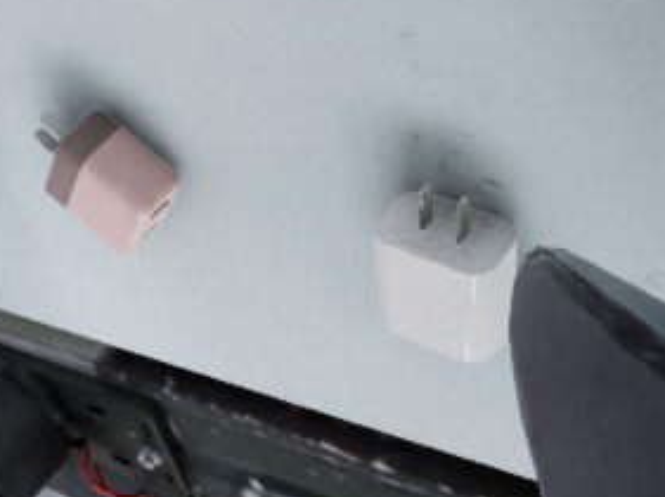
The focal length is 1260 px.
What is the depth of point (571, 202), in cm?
37.3
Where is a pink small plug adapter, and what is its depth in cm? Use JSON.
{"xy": [93, 150], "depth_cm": 48.2}
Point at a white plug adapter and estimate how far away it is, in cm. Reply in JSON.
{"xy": [467, 282], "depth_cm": 38.2}
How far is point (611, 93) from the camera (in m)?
0.338
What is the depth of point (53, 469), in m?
0.683
